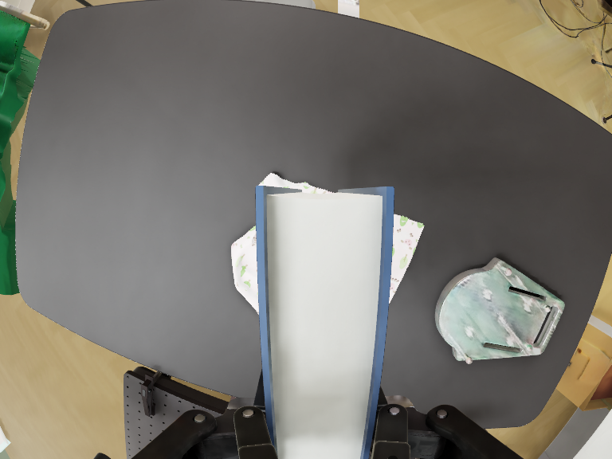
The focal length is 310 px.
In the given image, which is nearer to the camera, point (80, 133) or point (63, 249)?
point (80, 133)

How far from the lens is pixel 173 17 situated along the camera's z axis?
414 millimetres

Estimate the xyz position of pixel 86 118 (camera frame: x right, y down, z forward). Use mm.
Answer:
(-406, -205, 448)

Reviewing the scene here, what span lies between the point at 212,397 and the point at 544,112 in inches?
32.65

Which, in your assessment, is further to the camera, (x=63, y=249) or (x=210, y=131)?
(x=63, y=249)

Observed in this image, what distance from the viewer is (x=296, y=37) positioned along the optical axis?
41.5 centimetres

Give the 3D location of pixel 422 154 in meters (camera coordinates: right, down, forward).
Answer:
(0.175, -0.113, 0.434)

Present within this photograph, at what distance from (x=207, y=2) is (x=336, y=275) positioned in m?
0.531

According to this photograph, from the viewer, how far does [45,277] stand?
0.507 meters

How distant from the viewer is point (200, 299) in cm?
48.9

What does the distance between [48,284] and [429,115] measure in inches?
32.01

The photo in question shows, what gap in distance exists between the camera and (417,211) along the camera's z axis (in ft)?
1.471

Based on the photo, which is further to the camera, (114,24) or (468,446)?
(114,24)

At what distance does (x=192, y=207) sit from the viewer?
0.465m

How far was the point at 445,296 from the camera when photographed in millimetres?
450

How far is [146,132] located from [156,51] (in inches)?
5.72

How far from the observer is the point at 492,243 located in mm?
449

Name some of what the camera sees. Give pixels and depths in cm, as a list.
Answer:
- blue book [315,397]: 11.0 cm
- flat board [477,311]: 44.8 cm
